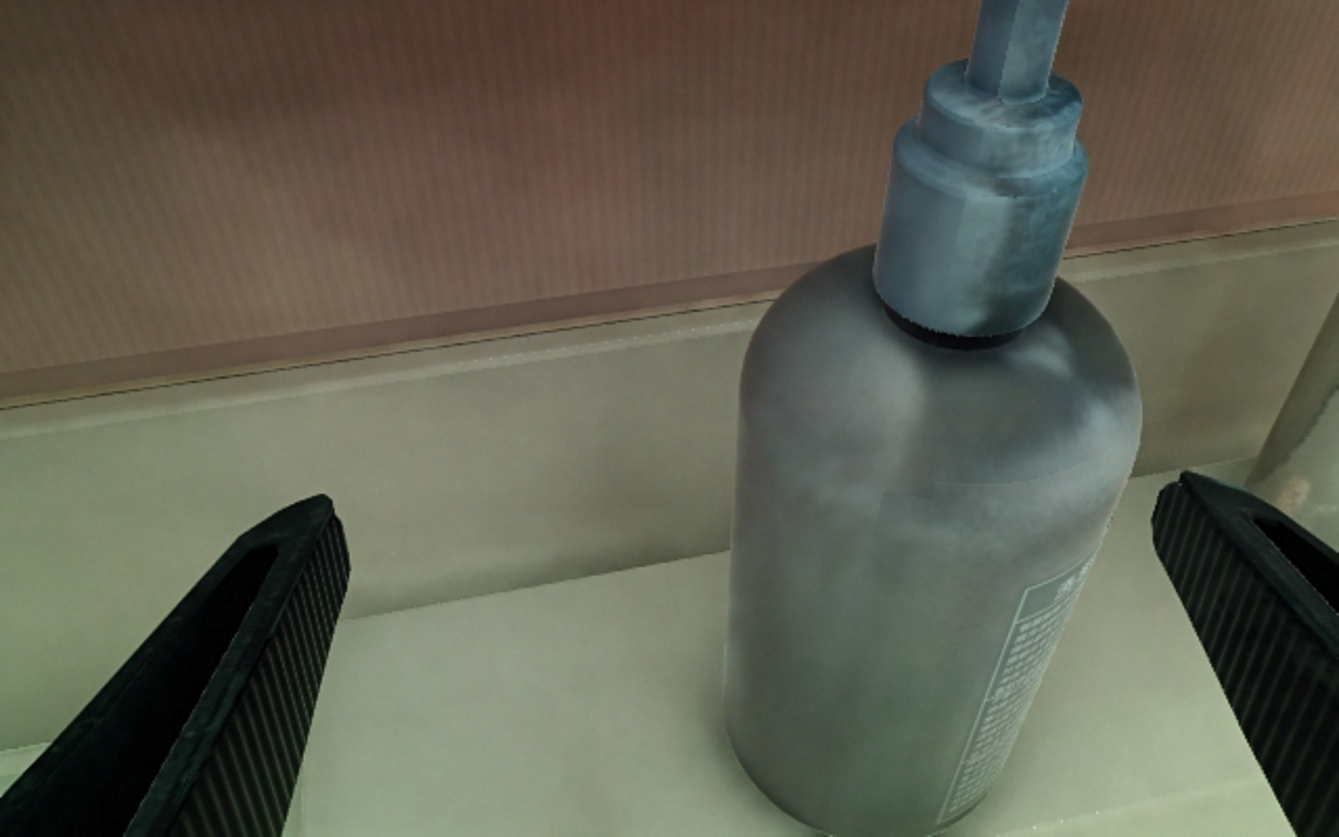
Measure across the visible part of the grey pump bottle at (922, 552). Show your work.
Actual span: about 6.6 cm
Opposite edges: (732, 518), (1083, 581)
Span in the image = sqrt((1083 - 732)^2 + (581 - 518)^2) = 357 px
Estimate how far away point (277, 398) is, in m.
0.271
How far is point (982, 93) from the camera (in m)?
0.151
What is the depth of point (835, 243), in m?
0.294
